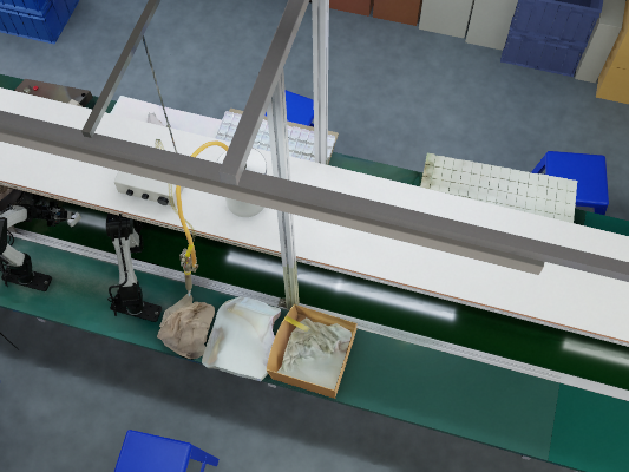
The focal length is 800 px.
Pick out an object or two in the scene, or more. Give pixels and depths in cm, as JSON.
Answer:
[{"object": "beige cloth rag", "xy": [192, 321], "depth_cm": 311.2}, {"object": "open cardboard carton", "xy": [279, 341], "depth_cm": 304.8}, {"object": "white folded cloth", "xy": [250, 349], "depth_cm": 304.5}]

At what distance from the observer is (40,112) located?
3139 millimetres

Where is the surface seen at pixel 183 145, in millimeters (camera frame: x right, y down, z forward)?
(-501, -345, 3059)

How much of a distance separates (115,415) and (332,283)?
51.61 inches

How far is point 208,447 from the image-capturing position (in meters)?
3.685

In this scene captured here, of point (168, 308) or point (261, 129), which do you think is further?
point (261, 129)

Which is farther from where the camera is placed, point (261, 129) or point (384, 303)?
point (261, 129)

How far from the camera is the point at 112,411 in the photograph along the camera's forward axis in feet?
12.364

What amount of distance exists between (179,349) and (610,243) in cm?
163.5

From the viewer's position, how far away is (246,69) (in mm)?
4719

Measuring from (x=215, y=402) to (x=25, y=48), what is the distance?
252.2cm

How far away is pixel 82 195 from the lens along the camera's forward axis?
9.712 ft

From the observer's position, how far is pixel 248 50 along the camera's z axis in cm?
478.5

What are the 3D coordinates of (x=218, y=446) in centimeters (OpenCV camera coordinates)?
(-44.1, 97.1, 368.7)

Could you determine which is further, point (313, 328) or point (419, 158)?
point (419, 158)

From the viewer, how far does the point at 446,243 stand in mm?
1733

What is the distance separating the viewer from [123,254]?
9.891 ft

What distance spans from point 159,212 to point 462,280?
1.110 m
